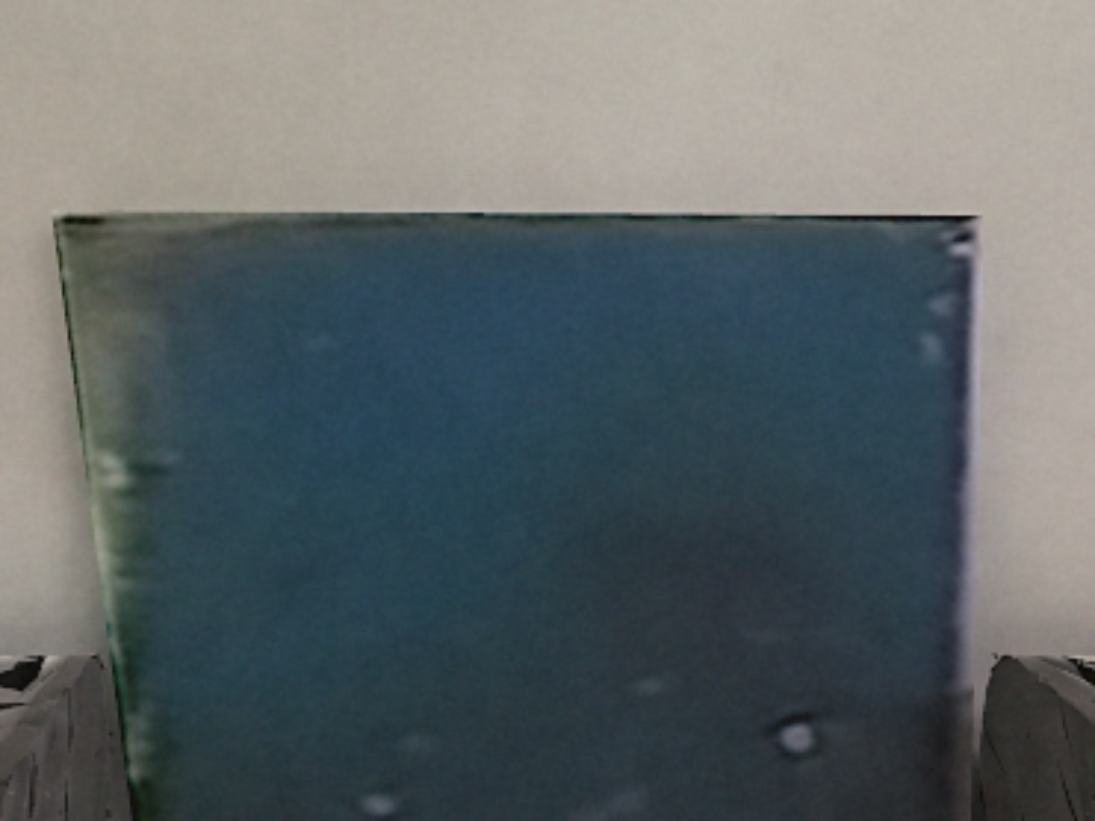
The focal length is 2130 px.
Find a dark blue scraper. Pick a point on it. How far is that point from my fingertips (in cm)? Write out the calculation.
Where the fingertips would meet: at (543, 709), depth ≈ 11.5 cm
Dark blue scraper: at (473, 730), depth ≈ 11.3 cm
Ahead = object depth - fingertip depth = 11.3 - 11.5 = -0.2 cm
Right of the fingertips ≈ -0.4 cm
Down from the fingertips ≈ 0.1 cm
Distance = √(ahead² + right² + down²) = √((-0.2)² + (-0.4)² + 0.1²) = 0.5 cm
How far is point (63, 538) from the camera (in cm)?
12.2
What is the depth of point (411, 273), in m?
0.129
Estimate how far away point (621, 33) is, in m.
0.140
